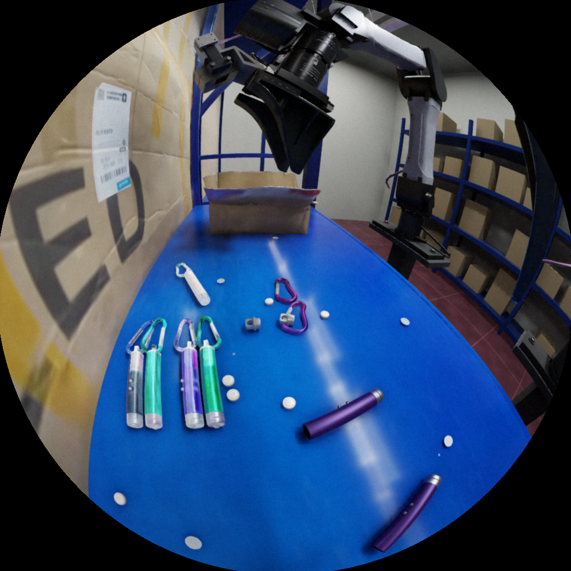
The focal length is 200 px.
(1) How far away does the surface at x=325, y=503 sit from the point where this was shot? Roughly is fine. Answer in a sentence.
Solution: The surface at x=325, y=503 has a depth from the camera of 0.06 m.
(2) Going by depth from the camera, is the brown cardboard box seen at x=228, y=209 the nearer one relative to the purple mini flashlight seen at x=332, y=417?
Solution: No
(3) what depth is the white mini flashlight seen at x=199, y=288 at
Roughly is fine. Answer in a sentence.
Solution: The distance between the lens and the white mini flashlight seen at x=199, y=288 is 0.21 m.
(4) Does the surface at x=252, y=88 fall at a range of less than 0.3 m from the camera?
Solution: Yes
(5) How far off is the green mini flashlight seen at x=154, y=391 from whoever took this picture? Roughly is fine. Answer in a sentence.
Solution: The green mini flashlight seen at x=154, y=391 appears at a camera distance of 0.11 m.
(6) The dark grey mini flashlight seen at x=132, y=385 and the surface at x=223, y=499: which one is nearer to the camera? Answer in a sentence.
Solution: Comparing how far the dark grey mini flashlight seen at x=132, y=385 and the surface at x=223, y=499 are from the camera, the nearer is the surface at x=223, y=499.
